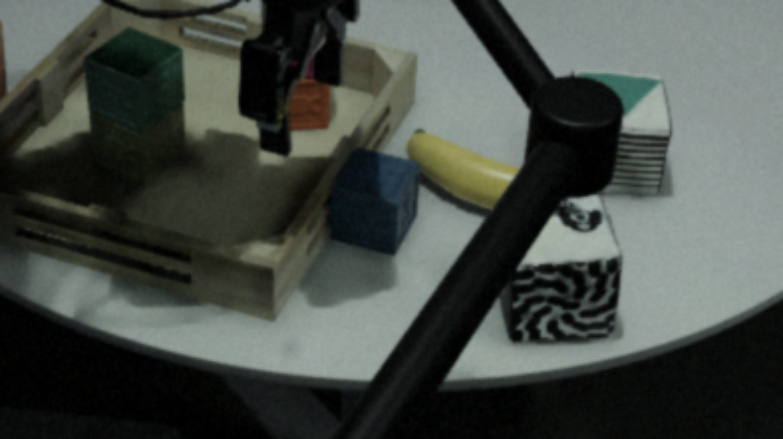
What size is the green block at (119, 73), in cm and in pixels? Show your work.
Actual span: about 8.8 cm
Edge pixels: (83, 59), (184, 99)
Apparent span = sqrt((184 - 83)^2 + (99 - 59)^2) = 109 px
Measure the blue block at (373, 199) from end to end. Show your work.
Actual span: about 7.4 cm
Edge pixels: (362, 247), (385, 155)
Apparent span = sqrt((385 - 362)^2 + (247 - 155)^2) = 95 px
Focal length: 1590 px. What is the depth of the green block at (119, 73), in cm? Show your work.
Distance = focal length * actual span / apparent span = 1590 * 8.8 / 109 = 128.4 cm
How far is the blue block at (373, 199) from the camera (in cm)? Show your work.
Distance = focal length * actual span / apparent span = 1590 * 7.4 / 95 = 123.9 cm
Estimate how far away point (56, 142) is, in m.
1.306
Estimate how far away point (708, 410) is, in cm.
214.1
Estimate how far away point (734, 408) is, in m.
2.148
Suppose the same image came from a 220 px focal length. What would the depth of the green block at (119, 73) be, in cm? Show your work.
Distance = focal length * actual span / apparent span = 220 * 8.8 / 109 = 17.8 cm
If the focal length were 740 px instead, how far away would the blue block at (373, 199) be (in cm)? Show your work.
Distance = focal length * actual span / apparent span = 740 * 7.4 / 95 = 57.6 cm
